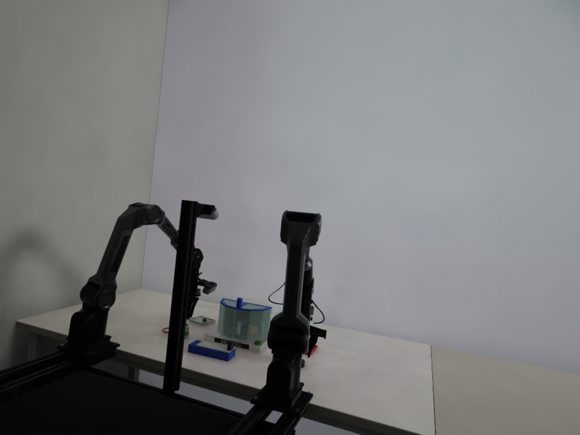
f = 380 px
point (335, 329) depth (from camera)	1.62 meters
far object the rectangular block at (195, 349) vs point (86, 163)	Point (86, 163)
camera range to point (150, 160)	1.93 meters
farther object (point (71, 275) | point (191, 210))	Point (71, 275)
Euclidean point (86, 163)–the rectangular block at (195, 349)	0.89 meters
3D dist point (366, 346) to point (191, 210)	0.88 meters
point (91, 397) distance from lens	0.90 meters
